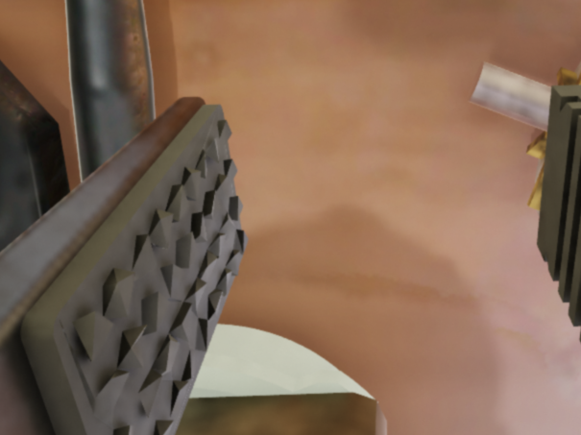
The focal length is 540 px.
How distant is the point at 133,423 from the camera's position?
48 mm

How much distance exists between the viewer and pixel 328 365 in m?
0.16

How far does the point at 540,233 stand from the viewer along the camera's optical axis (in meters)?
0.07

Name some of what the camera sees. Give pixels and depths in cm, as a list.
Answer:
- black screwdriver [105, 65]: 13.8 cm

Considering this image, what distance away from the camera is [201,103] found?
6.8 cm

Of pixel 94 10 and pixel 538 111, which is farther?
pixel 94 10

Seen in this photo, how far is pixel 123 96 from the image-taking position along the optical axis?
141mm

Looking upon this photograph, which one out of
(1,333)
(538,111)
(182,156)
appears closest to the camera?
(1,333)

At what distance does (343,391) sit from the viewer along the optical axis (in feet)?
0.44

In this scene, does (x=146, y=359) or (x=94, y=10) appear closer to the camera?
(x=146, y=359)

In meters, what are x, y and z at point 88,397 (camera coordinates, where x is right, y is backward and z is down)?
(-0.013, -0.042, 0.011)

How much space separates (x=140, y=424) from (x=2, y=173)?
12.7 cm

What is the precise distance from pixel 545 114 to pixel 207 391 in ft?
0.38

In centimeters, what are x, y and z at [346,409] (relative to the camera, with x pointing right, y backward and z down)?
(1.4, -12.8, 4.1)

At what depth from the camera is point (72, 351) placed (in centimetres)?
4.0

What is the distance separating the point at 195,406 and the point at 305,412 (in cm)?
2.5

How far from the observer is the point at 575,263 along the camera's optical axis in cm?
5.8
